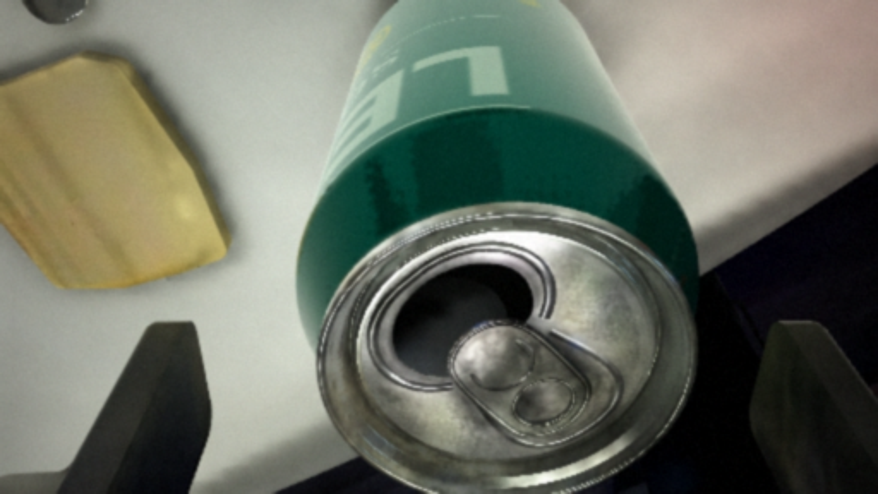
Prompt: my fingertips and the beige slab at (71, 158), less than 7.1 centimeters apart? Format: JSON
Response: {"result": false}

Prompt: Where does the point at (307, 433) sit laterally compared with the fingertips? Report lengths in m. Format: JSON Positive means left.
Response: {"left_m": 0.056}

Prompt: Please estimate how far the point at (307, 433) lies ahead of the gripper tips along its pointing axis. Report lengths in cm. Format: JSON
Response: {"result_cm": 10.3}

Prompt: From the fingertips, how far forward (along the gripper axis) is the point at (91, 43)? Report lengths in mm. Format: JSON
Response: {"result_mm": 101}

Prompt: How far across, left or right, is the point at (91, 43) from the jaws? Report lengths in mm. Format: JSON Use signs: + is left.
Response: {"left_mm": 102}

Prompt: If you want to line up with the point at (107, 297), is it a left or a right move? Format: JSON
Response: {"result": "left"}

